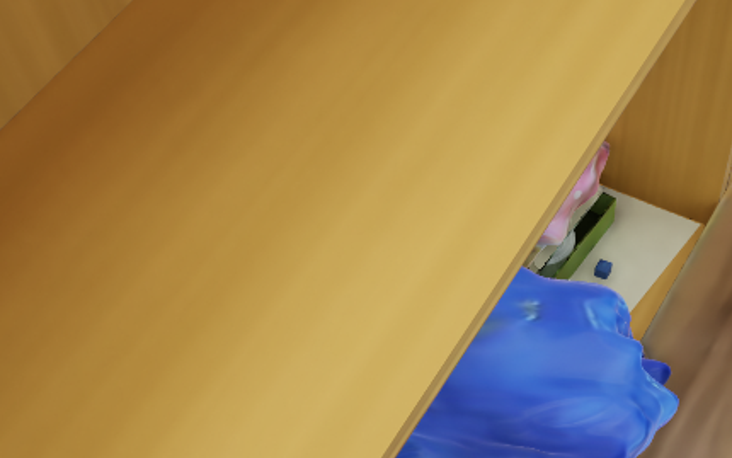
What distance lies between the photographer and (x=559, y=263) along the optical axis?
100.3 cm

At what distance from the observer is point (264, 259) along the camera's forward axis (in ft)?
1.746

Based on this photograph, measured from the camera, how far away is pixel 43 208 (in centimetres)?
57.0

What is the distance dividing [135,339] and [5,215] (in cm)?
11.5

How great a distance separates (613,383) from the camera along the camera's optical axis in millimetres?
796

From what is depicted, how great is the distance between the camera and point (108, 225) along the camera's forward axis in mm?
558

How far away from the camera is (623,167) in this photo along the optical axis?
3.436ft

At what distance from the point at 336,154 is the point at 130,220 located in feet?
0.368

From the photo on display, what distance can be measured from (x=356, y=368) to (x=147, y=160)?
0.581ft

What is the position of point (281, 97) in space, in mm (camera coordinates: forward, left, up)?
(597, 46, 72)

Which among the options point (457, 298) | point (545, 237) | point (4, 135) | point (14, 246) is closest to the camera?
point (457, 298)

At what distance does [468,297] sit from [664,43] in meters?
0.205

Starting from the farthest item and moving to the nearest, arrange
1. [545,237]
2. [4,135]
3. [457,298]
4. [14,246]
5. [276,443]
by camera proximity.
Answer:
[545,237] > [4,135] > [14,246] > [457,298] > [276,443]

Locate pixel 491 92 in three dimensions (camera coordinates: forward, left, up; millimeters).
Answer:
(580, -67, 73)

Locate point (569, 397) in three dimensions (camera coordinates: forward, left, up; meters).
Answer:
(0.778, -0.148, -0.122)

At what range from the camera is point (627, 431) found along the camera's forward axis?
0.771 metres

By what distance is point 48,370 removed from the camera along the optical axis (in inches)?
20.04

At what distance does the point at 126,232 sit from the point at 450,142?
0.568 feet

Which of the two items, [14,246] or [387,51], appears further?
[387,51]

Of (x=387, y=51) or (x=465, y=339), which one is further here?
(x=387, y=51)

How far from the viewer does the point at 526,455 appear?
718mm

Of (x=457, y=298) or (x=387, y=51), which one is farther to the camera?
(x=387, y=51)

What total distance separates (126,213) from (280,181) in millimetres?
81
